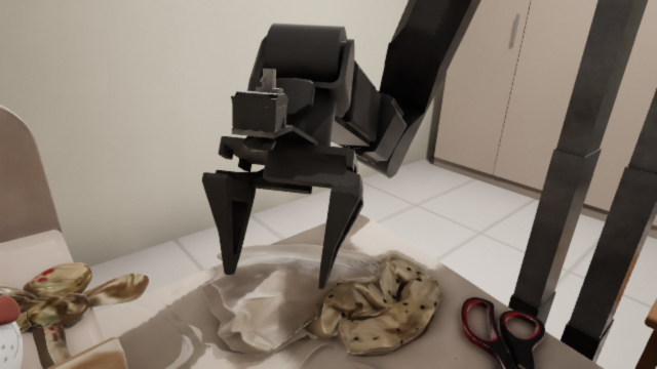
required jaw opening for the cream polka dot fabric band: 7.8 centimetres
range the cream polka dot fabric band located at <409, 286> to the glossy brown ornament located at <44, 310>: 35.4 centimetres
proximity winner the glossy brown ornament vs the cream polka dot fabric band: The glossy brown ornament
